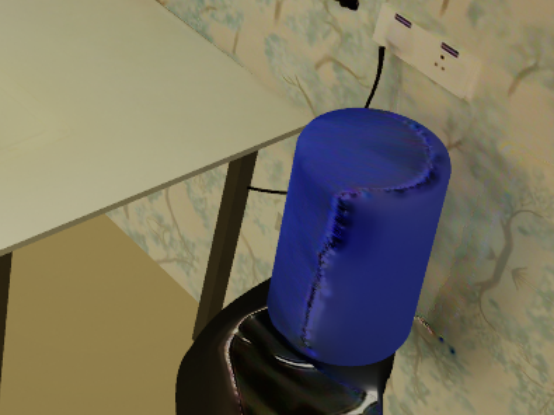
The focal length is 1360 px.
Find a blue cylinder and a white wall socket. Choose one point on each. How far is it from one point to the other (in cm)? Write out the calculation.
Blue cylinder: at (330, 278), depth: about 238.0 cm
White wall socket: at (399, 42), depth: about 259.1 cm
Difference in the image plane: about 46.7 cm
Depth difference = 259.1 - 238.0 = 21.1 cm
Straight-line distance = sqrt(difference in the image plane^2 + depth difference^2) = sqrt(46.7^2 + 21.1^2) = 51.2 cm
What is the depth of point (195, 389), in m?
2.649
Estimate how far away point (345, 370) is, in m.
2.530
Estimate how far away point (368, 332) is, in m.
2.444
